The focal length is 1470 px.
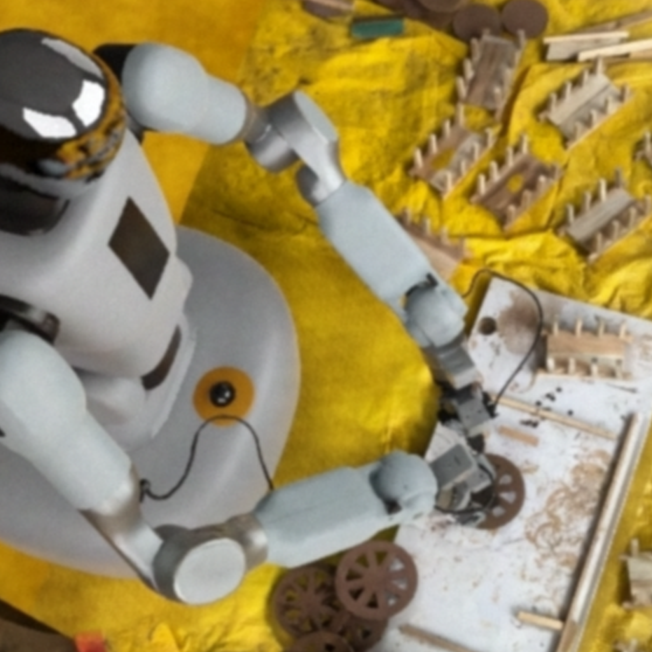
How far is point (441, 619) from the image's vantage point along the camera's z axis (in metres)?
2.325

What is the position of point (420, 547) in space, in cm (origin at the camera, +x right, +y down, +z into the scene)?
(15.3, 35.9, 237.8)

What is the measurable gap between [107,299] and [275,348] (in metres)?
0.543

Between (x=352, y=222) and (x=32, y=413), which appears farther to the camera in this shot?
(x=352, y=222)

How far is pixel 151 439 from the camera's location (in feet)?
7.343

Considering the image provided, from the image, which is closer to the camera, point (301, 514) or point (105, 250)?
point (105, 250)

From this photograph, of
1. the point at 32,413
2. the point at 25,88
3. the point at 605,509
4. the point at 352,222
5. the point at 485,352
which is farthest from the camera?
the point at 485,352

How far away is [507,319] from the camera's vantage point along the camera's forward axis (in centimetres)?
253.1

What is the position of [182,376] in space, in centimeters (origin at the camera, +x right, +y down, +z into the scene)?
(-21.9, 7.8, 227.3)

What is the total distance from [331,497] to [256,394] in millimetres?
316

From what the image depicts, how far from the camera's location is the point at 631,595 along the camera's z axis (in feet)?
7.598

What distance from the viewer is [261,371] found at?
228.0 centimetres

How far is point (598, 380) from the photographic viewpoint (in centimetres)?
245.6

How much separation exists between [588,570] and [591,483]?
151 mm

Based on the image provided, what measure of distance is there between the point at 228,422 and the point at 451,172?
0.712 meters

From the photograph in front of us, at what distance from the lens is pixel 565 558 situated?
7.671 feet

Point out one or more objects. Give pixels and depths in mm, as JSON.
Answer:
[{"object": "white work board", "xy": [464, 607], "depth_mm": 2328}, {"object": "brown wheel", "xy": [313, 593], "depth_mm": 2370}]

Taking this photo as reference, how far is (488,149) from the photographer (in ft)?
8.822
